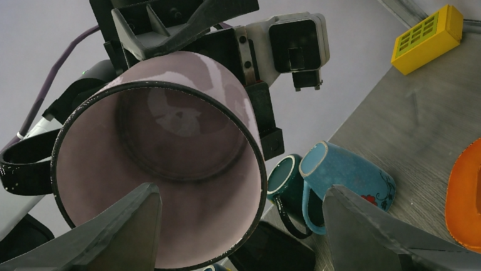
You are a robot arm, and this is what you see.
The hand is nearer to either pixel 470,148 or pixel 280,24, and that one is pixel 280,24.
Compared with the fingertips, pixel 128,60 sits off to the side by 7.7cm left.
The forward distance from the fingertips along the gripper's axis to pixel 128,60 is 14.9cm.
